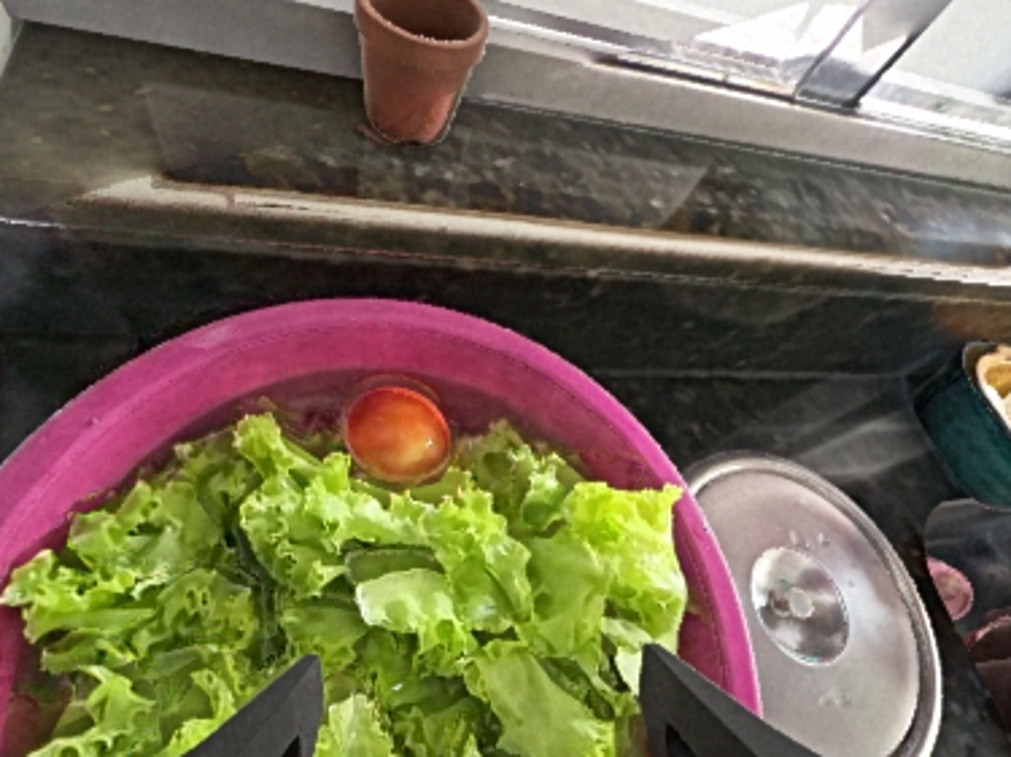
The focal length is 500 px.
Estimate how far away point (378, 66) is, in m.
0.208
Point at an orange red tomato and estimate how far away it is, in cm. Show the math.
Position in the image: (405, 448)
Edge pixels: (347, 432), (447, 432)
Apparent size = 447 − 347 = 100 px
Physical size ≈ 4.9 cm
Distance = focal length × physical size / apparent size = 500 × 4.9 / 100 = 24.5 cm
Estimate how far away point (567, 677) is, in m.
0.222
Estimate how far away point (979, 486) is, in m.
0.414
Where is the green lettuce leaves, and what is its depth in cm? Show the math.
Position in the image: (397, 596)
Edge pixels: (270, 575), (493, 493)
Apparent size = √((493 − 270)² + (575 − 493)²) = 238 px
Physical size ≈ 9.6 cm
Distance = focal length × physical size / apparent size = 500 × 9.6 / 238 = 20.2 cm
